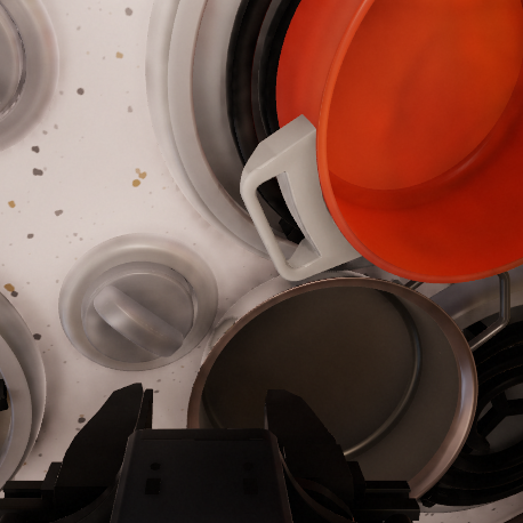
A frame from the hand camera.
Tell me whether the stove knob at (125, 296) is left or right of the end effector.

left

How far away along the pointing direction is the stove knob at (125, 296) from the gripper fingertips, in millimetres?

around 13 millimetres

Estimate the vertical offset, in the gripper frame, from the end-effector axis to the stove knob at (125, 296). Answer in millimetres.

up 35 millimetres

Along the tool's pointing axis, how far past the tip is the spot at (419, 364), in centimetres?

around 4.2 centimetres

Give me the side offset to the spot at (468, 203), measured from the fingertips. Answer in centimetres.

right 7.6 centimetres

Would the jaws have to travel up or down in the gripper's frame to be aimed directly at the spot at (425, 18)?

up

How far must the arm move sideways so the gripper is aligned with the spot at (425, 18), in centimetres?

right 5.7 centimetres

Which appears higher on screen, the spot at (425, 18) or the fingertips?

the spot at (425, 18)

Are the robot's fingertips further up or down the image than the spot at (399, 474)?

up

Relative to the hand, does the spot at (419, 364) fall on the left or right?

right

